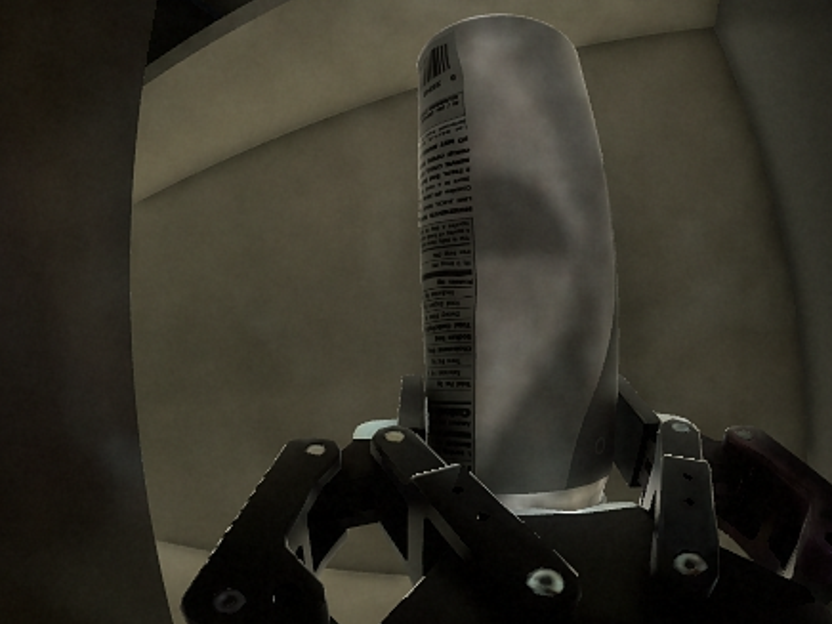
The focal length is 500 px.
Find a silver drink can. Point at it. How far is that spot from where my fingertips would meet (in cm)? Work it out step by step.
Where the fingertips would meet: pixel (510, 395), depth ~ 16.9 cm
Silver drink can: pixel (518, 432), depth ~ 12.8 cm
Forward = object depth - fingertip depth = 12.8 - 16.9 = -4.1 cm
Right of the fingertips ~ -0.6 cm
Down from the fingertips ~ 0.5 cm
Distance = sqrt(forward**2 + right**2 + down**2) = sqrt((-4.1)**2 + (-0.6)**2 + 0.5**2) = 4.2 cm
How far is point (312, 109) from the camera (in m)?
0.244
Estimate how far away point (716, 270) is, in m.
0.178
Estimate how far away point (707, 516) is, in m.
0.078
